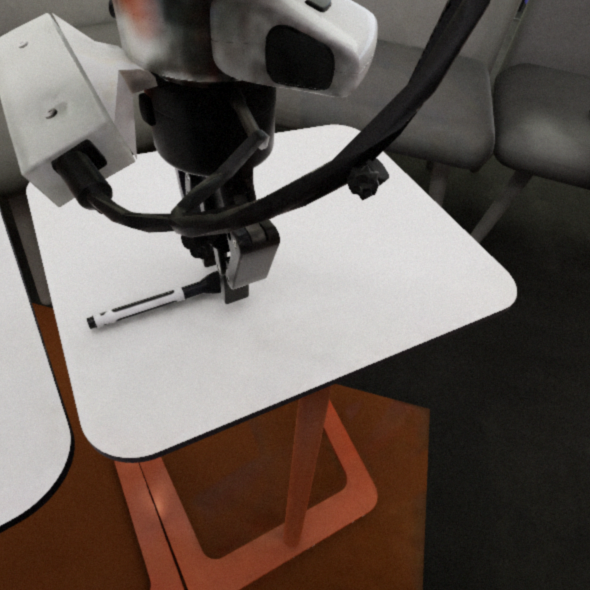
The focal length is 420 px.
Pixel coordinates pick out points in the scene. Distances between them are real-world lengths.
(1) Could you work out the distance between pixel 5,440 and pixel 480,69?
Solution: approximately 150.5 centimeters
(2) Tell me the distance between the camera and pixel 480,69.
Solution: approximately 129.8 centimeters
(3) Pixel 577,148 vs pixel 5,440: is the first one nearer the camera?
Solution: no
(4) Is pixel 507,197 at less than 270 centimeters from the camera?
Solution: yes
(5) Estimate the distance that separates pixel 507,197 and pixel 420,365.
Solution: approximately 57.8 centimeters
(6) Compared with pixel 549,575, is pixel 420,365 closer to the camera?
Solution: no
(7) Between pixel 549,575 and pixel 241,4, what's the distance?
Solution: approximately 104.2 centimeters
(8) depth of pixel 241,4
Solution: approximately 17.5 centimeters
